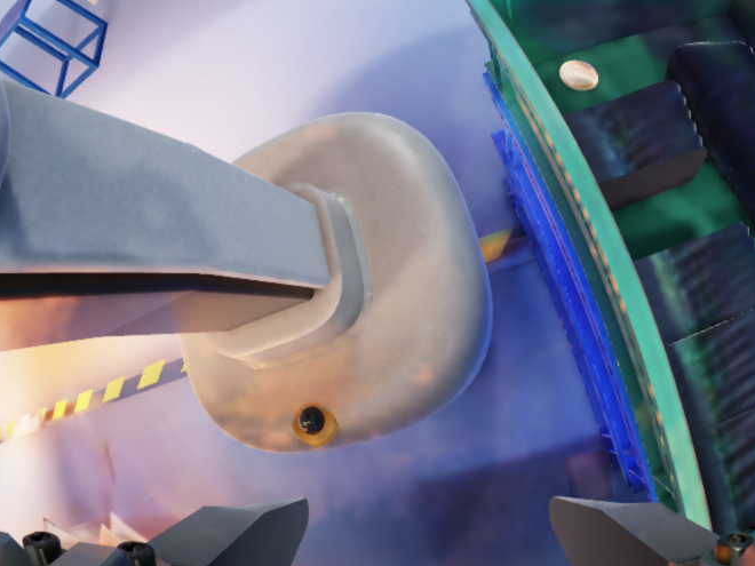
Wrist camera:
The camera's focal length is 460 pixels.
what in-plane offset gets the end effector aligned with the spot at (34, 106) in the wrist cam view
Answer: 231 mm left and 181 mm up
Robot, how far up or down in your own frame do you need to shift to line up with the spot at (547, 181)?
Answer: 240 mm up
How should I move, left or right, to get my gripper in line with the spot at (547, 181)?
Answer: right
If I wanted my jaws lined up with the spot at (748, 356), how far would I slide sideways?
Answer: 279 mm right
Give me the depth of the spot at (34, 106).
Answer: 183 mm
